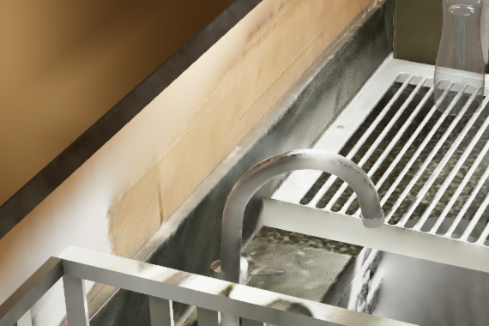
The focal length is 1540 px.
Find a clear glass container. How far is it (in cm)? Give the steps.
Pixel: (461, 72)
Endpoints: (437, 53), (482, 53)
Apparent span = 482 − 437 = 45 px
Real span ≈ 5.2 cm
Depth = focal length × real span ÷ apparent span = 1540 × 5.2 ÷ 45 = 178.0 cm
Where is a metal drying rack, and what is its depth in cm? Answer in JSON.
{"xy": [416, 245], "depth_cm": 158.0}
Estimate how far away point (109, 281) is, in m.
1.195
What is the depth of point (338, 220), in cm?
161.1
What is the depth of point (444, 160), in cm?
172.3
